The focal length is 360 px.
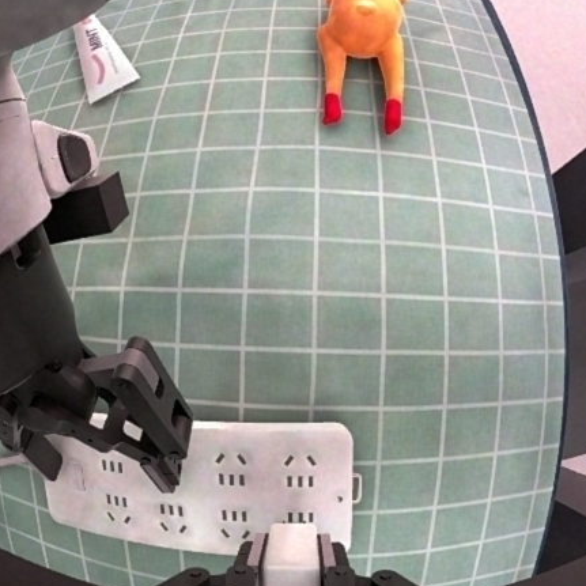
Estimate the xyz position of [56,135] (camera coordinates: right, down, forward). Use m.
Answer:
(-0.103, -0.070, 0.122)

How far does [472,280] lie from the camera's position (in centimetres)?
24.2

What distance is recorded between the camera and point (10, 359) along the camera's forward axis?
0.098 metres

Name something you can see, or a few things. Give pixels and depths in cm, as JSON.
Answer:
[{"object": "white toothpaste tube", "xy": [113, 67], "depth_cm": 27.7}]

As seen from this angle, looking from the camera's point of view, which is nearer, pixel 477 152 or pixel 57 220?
pixel 57 220

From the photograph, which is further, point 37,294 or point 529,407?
point 529,407

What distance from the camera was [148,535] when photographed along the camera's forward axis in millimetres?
188

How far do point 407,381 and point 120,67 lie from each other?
1.254ft

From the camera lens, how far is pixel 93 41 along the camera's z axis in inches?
10.93

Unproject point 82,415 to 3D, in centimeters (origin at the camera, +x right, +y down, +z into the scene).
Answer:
(-9.7, 5.4, 13.7)

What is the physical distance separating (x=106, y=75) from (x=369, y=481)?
42.4 centimetres

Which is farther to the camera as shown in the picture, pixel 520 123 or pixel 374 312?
pixel 520 123

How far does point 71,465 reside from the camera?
19.6 centimetres

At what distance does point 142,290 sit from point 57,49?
35.6 centimetres

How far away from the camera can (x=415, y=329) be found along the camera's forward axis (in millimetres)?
237

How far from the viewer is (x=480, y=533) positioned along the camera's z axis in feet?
0.680

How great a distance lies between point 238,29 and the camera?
291mm

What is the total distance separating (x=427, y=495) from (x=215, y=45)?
16.97 inches
